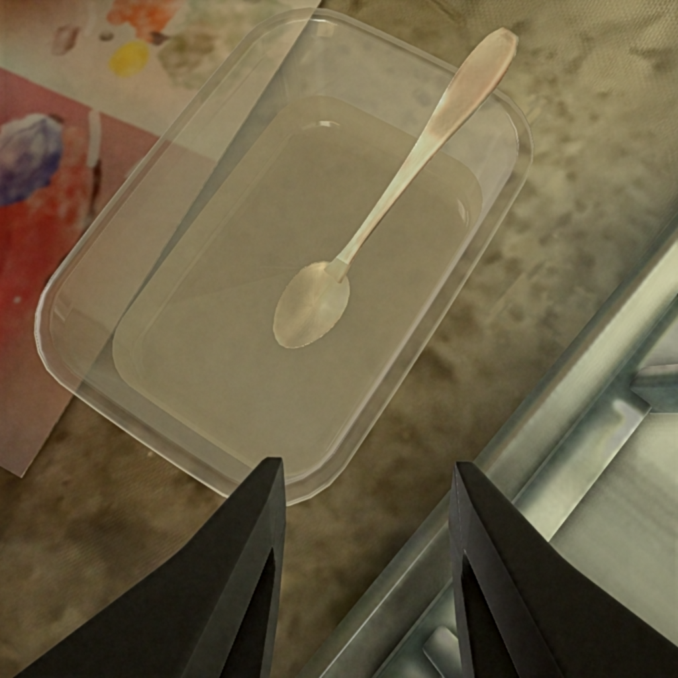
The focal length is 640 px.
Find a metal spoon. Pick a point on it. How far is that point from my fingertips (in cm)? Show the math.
Where the fingertips would meet: at (367, 486), depth ~ 11.1 cm
Metal spoon: at (488, 56), depth ~ 20.2 cm
Ahead = object depth - fingertip depth = 20.2 - 11.1 = 9.1 cm
Right of the fingertips ~ 4.2 cm
Down from the fingertips ~ -11.4 cm
Total distance = sqrt(ahead**2 + right**2 + down**2) = sqrt(9.1**2 + 4.2**2 + (-11.4)**2) = 15.2 cm
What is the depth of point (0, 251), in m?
0.258
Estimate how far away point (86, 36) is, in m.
0.286
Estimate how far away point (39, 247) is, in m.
0.257
